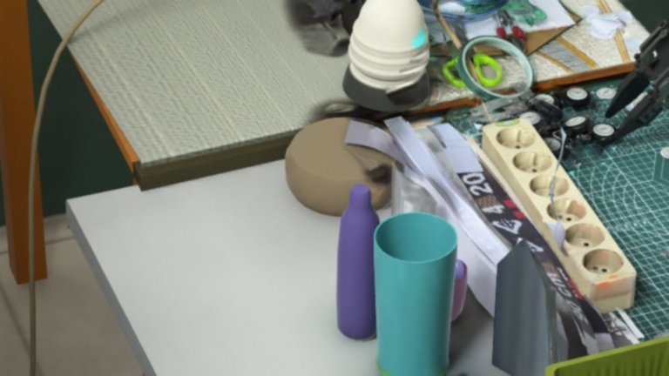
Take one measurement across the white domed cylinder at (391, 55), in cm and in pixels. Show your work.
Physical size ≈ 8.6 cm
Edges: (348, 55), (429, 55)
Apparent size = 429 - 348 = 81 px
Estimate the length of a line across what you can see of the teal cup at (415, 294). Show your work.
Physical size ≈ 7.2 cm
Edges: (375, 294), (452, 294)
Apparent size = 452 - 375 = 77 px
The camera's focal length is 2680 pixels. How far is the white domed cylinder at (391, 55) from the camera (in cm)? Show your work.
Depth = focal length · physical size / apparent size = 2680 · 8.6 / 81 = 284.5 cm
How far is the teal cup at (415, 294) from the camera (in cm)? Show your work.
Depth = focal length · physical size / apparent size = 2680 · 7.2 / 77 = 250.6 cm
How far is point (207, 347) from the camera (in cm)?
258.6
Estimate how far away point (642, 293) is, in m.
2.653
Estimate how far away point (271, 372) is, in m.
2.557
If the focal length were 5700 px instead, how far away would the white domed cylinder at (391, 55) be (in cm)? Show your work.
Depth = focal length · physical size / apparent size = 5700 · 8.6 / 81 = 605.2 cm
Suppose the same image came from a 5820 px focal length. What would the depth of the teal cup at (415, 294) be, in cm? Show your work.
Depth = focal length · physical size / apparent size = 5820 · 7.2 / 77 = 544.2 cm
